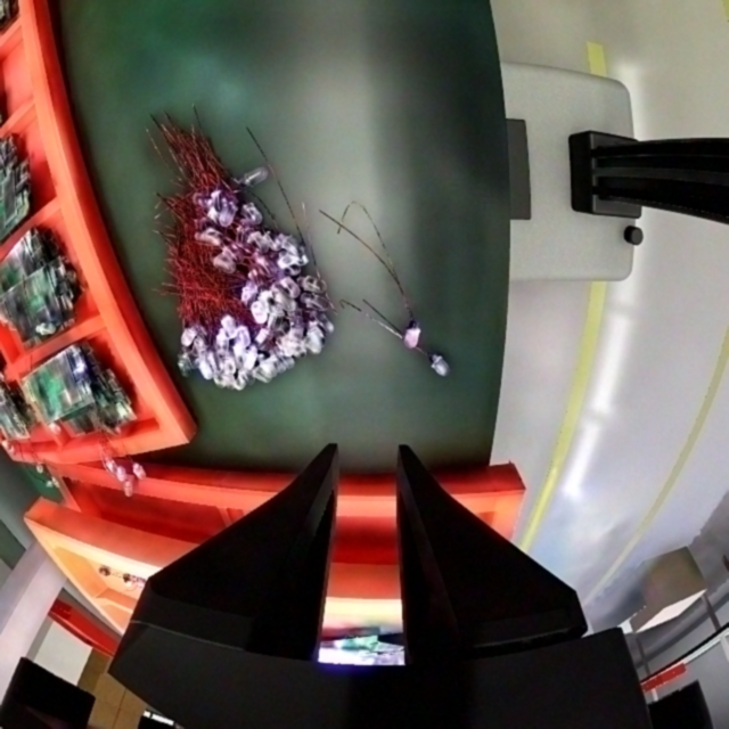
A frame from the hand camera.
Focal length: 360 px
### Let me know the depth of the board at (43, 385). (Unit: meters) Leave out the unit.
0.173

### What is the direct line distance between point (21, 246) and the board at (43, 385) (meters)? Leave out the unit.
0.095

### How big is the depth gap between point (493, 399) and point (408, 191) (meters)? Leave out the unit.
0.046

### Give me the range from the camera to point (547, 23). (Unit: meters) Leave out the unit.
0.513

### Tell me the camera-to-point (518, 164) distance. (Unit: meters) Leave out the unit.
0.544

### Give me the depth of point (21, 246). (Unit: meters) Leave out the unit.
0.137

